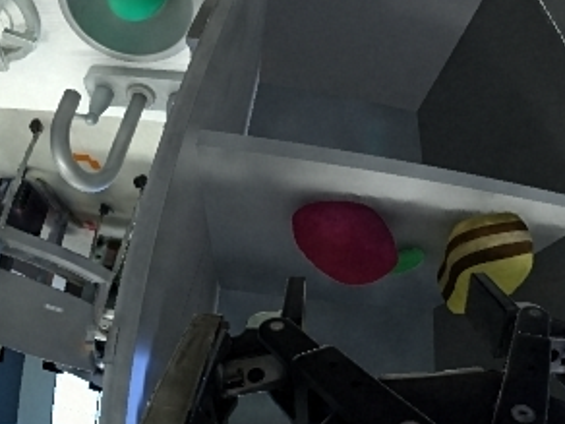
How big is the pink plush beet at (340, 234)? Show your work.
Real size ≈ 5.8 cm
Endpoints: (306, 204), (386, 275)
Size in the image = √((386 - 306)² + (275 - 204)²) = 107 px
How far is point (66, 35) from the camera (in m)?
0.335
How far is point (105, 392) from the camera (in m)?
0.093
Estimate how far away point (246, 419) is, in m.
0.328
